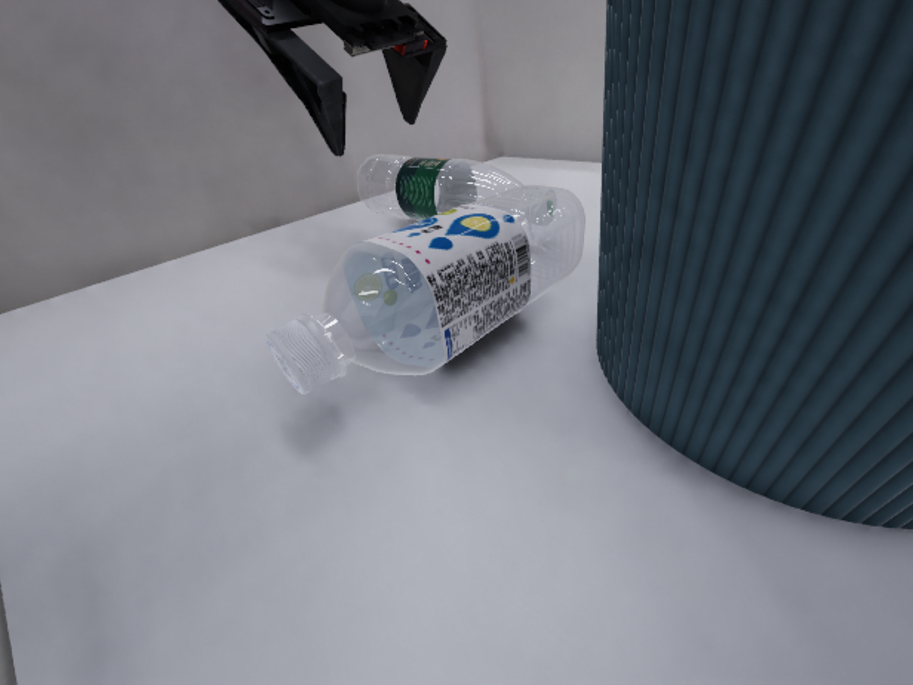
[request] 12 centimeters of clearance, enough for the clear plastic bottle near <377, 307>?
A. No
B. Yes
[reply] B
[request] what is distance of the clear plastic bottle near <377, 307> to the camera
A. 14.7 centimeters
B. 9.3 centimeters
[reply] A
